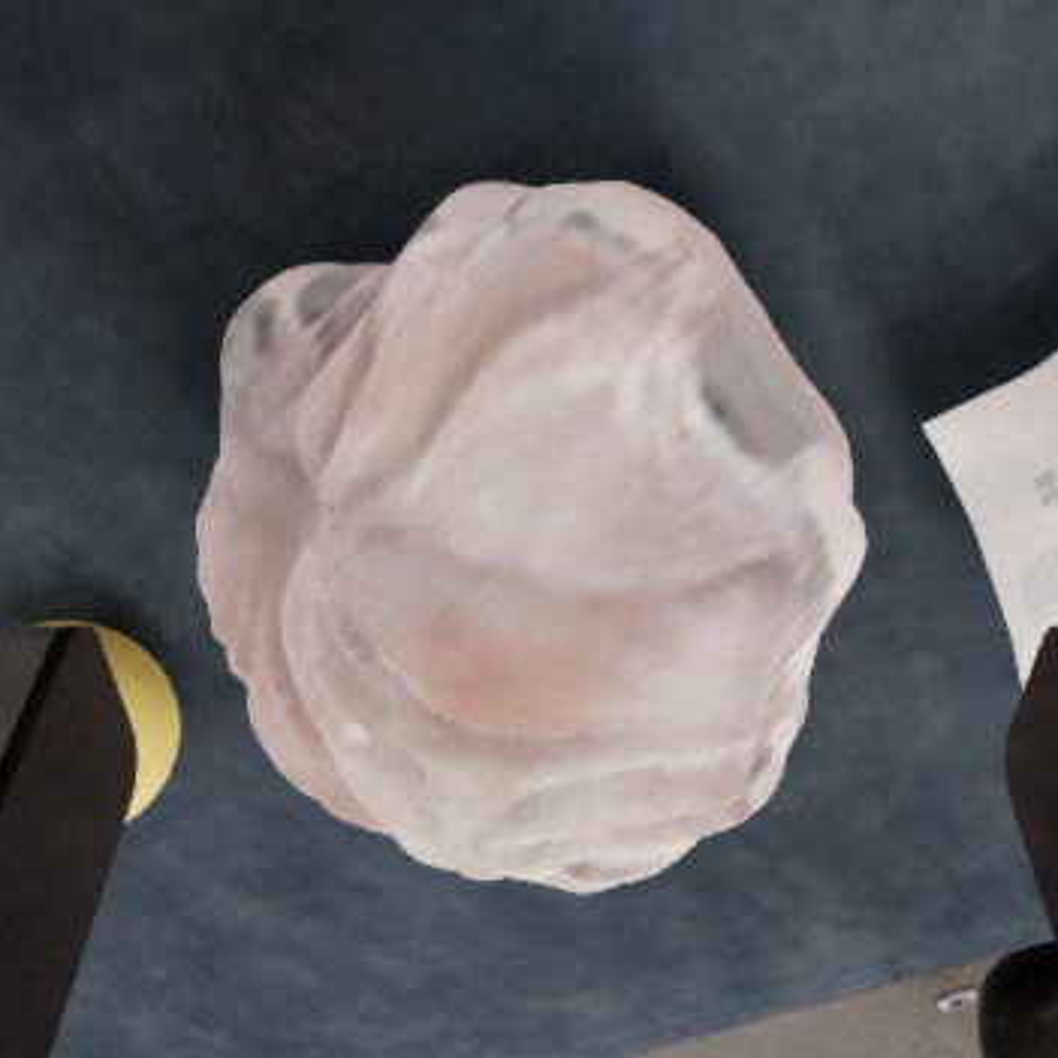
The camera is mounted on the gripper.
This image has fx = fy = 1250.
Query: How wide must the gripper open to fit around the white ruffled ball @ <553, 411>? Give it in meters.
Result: About 0.097 m.
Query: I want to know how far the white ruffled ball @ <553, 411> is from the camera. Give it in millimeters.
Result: About 167 mm.
